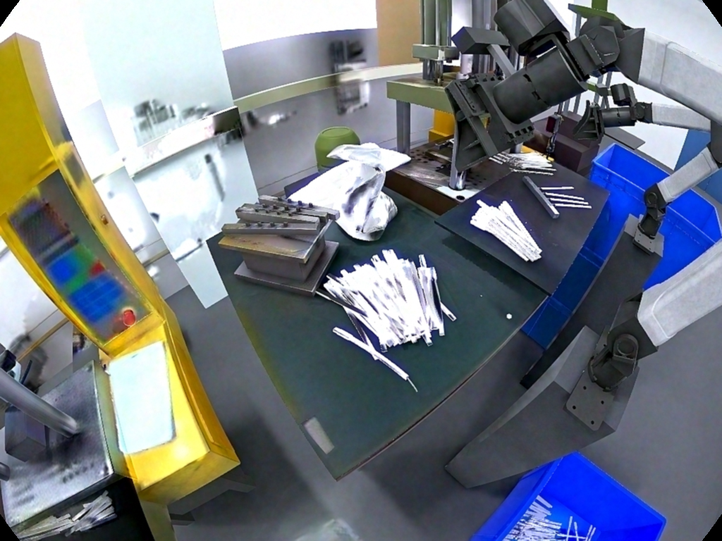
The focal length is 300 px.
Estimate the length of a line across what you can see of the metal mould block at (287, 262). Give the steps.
Physical size ≈ 22.9 cm
Opposite edges: (235, 270), (335, 255)
Apparent size = sqrt((335 - 235)^2 + (270 - 255)^2) = 101 px
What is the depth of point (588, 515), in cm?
68.9
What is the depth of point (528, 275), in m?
0.51
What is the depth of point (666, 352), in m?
1.18
